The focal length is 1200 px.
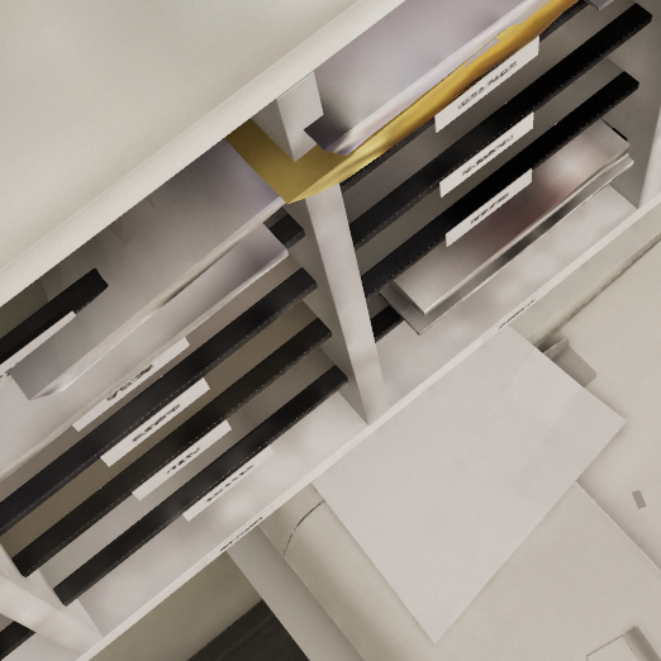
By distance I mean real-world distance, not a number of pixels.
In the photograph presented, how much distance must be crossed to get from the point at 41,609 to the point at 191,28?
365 millimetres

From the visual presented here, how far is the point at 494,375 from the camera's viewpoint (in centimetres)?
108.2

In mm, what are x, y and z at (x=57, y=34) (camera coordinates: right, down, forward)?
(-108, -117, 466)

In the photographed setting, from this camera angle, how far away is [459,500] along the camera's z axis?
103.9 centimetres

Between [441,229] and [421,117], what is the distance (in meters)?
0.200

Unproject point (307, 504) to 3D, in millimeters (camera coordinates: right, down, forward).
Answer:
(-21, 152, 1052)

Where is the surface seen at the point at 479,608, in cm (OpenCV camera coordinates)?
(12.1, 22.8, 100.0)

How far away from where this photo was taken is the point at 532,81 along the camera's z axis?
0.673 m

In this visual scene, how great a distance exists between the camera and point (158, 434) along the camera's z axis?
0.680 meters

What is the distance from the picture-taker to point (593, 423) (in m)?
1.067

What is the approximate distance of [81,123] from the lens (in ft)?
1.465

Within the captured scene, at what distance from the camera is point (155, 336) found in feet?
1.799

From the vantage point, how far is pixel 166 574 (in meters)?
0.784

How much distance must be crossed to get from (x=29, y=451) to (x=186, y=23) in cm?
20.5

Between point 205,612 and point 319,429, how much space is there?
120.2 cm

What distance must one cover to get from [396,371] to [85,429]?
0.271 metres

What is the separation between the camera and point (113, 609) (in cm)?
77.8
